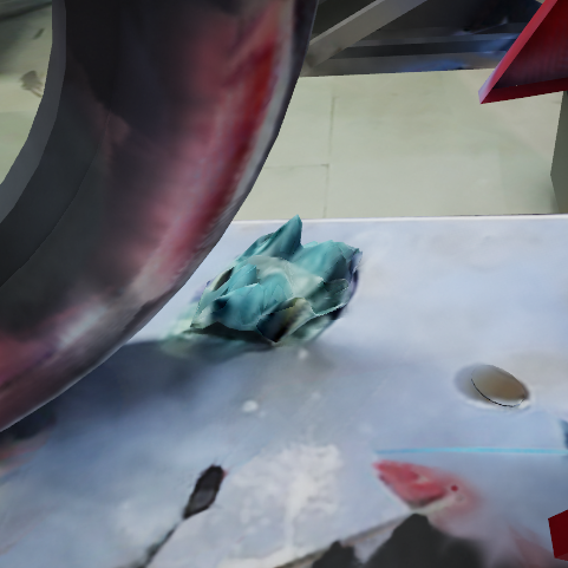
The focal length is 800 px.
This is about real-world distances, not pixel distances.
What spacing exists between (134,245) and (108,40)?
10.6 cm

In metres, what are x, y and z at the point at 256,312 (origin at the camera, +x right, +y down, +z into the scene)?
(-0.019, 0.020, 0.563)

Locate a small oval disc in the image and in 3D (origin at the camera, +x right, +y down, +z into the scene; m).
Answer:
(491, 387), at (0.134, 0.067, 0.515)

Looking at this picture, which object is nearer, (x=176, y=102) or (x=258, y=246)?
(x=176, y=102)

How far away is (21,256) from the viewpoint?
420 mm

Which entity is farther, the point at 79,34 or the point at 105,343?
the point at 105,343

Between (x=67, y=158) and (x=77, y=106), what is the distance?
2.9 cm

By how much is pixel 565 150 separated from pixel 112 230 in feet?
4.197

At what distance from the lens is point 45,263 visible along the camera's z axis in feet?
1.374

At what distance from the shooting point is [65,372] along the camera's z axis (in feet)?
1.501

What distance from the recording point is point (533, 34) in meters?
0.378

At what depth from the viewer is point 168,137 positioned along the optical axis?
0.370 metres

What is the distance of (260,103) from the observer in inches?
14.54

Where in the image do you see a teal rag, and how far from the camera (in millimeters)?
(308,274), 579 millimeters

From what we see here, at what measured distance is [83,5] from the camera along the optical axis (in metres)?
0.335

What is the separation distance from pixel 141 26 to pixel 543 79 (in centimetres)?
19.7

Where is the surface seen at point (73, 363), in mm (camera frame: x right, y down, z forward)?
(-119, 45, 454)

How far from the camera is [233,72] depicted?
348 millimetres

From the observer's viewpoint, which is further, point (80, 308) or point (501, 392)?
point (501, 392)
